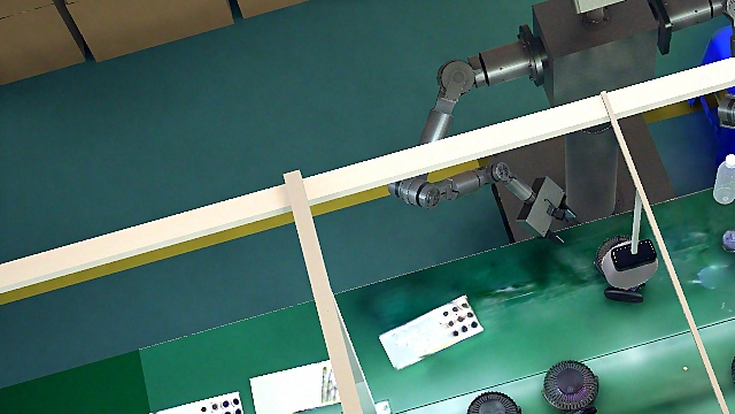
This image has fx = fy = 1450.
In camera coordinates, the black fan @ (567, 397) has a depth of 403 cm.
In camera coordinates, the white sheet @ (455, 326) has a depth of 421 cm.
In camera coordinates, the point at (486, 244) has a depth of 512 cm.
